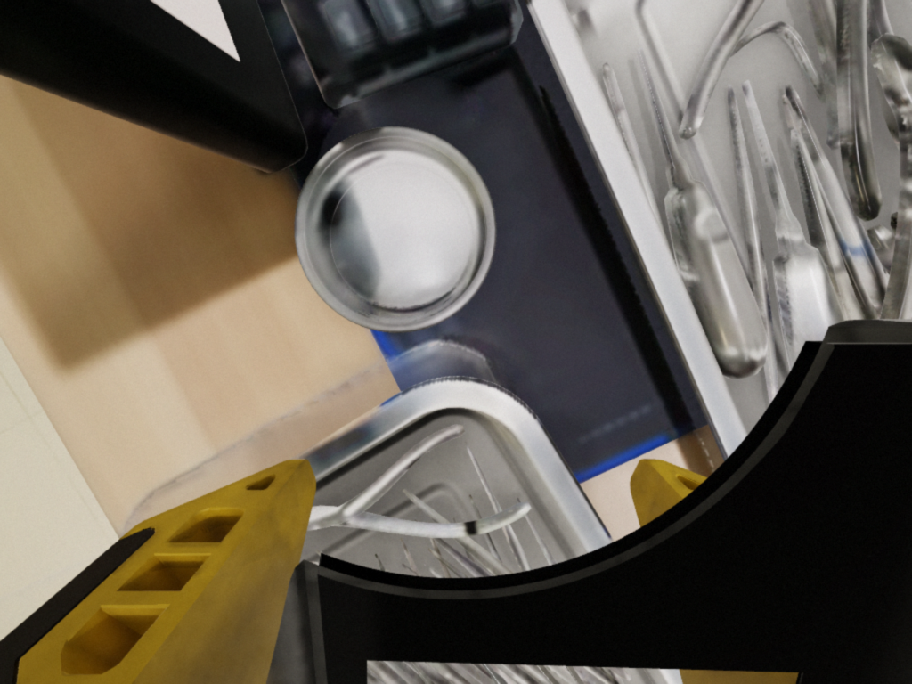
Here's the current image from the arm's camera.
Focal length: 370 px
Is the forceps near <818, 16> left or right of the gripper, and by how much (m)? Right: 0.145 metres.
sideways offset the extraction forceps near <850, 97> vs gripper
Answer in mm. Right: 154 millimetres.
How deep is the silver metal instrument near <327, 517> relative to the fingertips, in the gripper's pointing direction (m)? About 0.024 metres.
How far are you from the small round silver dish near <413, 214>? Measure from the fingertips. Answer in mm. About 114 millimetres.
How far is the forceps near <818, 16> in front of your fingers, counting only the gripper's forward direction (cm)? About 14.0 centimetres.
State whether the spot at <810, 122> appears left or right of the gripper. Right.
